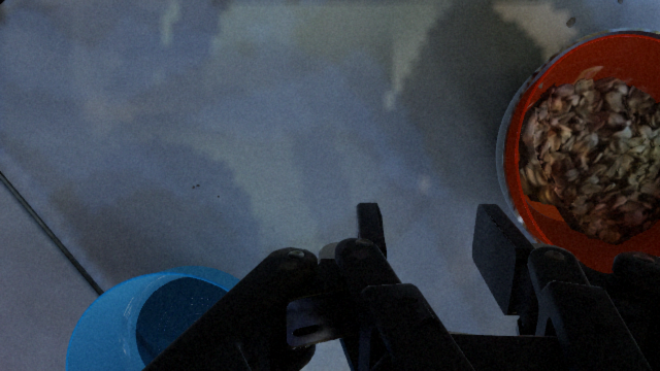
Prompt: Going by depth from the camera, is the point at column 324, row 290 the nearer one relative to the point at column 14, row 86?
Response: yes

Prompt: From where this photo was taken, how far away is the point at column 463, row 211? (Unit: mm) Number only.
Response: 297

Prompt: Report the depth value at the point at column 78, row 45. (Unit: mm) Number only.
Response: 283

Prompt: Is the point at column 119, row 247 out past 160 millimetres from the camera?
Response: yes

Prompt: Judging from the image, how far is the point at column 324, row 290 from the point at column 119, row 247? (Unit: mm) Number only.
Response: 222

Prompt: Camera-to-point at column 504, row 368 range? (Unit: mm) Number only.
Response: 87

